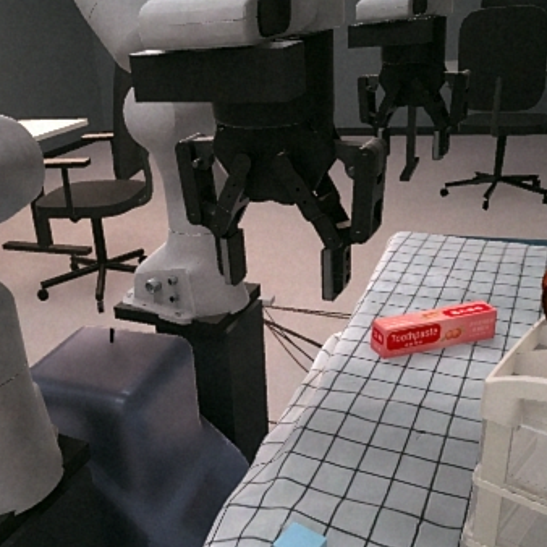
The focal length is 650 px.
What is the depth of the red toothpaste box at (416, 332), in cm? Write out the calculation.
Real size ≈ 18.6 cm
Edges: (370, 341), (496, 318)
Size in pixels = √((496 - 370)² + (341 - 318)²) = 128 px
Distance = focal length · real size / size in pixels = 650 · 18.6 / 128 = 94.5 cm
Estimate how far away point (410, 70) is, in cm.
78.3
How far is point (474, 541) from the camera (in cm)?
51.6
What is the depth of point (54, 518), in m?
0.706
